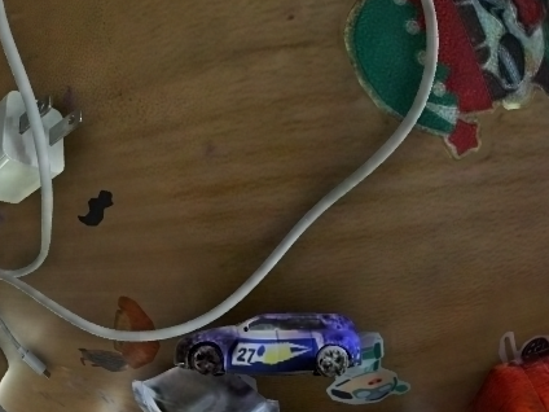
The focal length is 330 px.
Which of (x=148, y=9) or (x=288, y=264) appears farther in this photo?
(x=288, y=264)

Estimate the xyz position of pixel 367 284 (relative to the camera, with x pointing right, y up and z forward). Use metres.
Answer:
(0.036, -0.030, 0.122)

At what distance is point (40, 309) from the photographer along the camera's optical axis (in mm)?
140

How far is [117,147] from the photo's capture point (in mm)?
104

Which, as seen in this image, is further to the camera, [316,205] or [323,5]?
[316,205]

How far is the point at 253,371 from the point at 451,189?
9.2 centimetres

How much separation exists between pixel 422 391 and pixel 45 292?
0.209 meters

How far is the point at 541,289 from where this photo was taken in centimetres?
12.2

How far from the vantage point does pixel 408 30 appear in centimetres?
8.5

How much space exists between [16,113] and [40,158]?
2.4 cm

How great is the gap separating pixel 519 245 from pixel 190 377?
163mm

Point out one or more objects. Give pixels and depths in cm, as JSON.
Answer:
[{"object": "white charger cable", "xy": [18, 65], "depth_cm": 6.1}, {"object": "toy car", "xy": [288, 341], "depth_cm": 10.3}]

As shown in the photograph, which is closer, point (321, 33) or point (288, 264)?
point (321, 33)

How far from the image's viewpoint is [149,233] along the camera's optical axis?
11.7 centimetres

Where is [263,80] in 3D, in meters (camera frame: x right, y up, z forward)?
(-0.003, 0.038, 0.094)

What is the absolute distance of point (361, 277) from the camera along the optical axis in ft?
0.395

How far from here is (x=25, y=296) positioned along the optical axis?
0.450 feet

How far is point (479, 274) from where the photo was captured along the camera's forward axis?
11.8 centimetres
